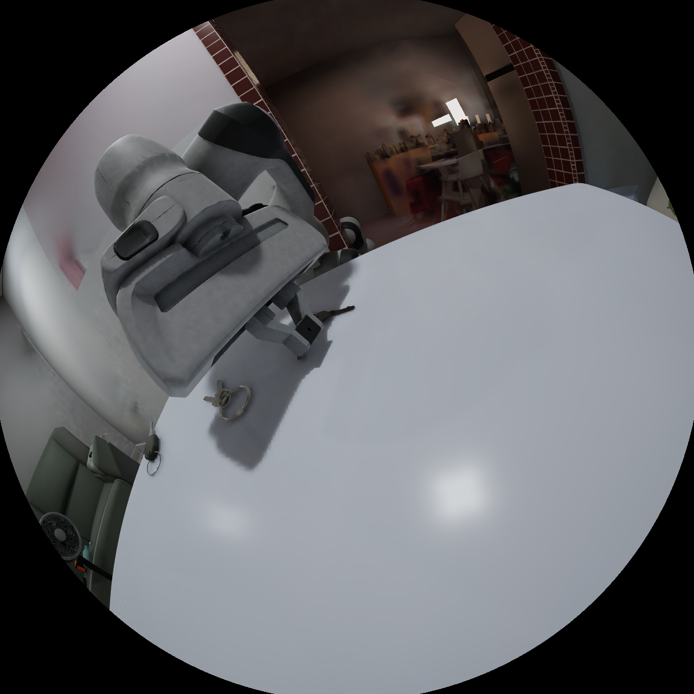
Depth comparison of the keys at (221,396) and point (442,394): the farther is the keys at (221,396).
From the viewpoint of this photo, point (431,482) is 94 mm away.
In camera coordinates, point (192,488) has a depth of 150 mm.
